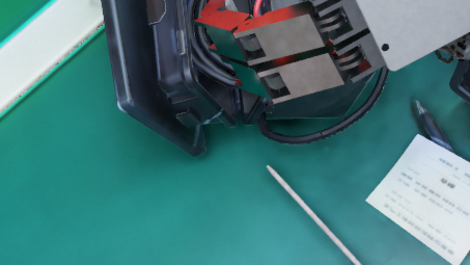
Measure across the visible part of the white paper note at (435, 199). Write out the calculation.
Real size ≈ 6.7 cm
Edge pixels: (411, 233), (464, 160)
Size in the image = √((464 - 411)² + (233 - 160)²) = 90 px
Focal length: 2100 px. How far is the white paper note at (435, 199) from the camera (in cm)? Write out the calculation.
Distance = focal length · real size / size in the image = 2100 · 6.7 / 90 = 156.3 cm
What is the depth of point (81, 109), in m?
1.590
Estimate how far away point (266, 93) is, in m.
1.372
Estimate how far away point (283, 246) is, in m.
1.530
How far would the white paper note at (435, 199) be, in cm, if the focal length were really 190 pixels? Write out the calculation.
Distance = focal length · real size / size in the image = 190 · 6.7 / 90 = 14.1 cm
